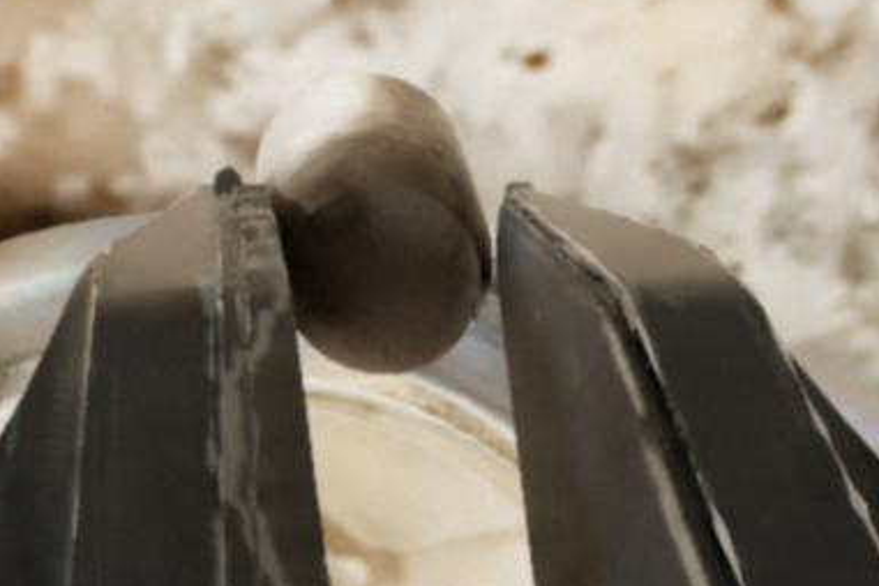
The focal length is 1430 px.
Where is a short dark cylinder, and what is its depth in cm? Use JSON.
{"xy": [402, 181], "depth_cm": 9.5}
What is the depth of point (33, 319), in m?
0.142
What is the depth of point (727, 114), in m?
0.150
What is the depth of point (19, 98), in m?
0.148
